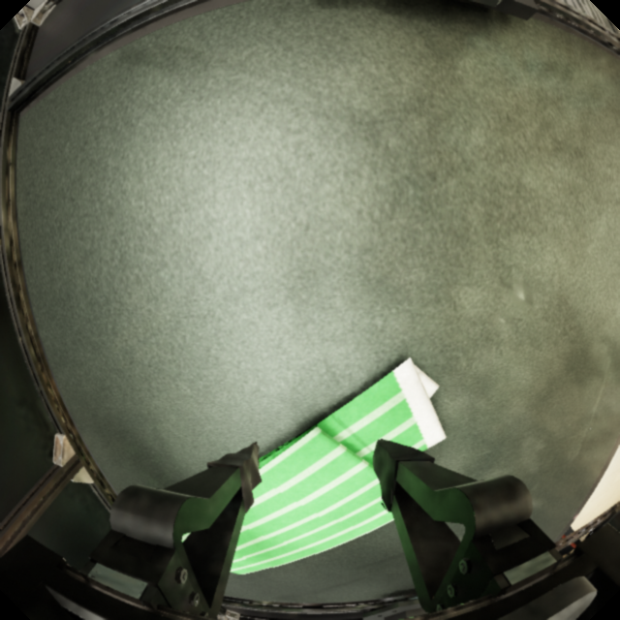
Along the tool's pointing axis, how far past the tip is the point at (462, 199)? Reply in plain English.
The approach-axis offset between the TCP and the point at (462, 199) is 4.5 centimeters.
how far to the point at (147, 225) from gripper tips in each direction
Reply in plain English.
Getting the fingertips onto the point at (147, 225) requires moving 12.0 centimeters left, 12.6 centimeters up and 5.8 centimeters forward.
How far should the fingers shift up or down, in the wrist frame, to be in line with the point at (73, 217)? Reply in plain English.
In the wrist camera image, the vertical offset of the point at (73, 217) from the gripper's pointing line is 14.4 centimeters up.
The point at (462, 199) is the target. How far do I shift sideways and vertically to align? Reply in plain English.
Centering the claw on the point at (462, 199) means moving it 9.8 centimeters right and 14.0 centimeters up.
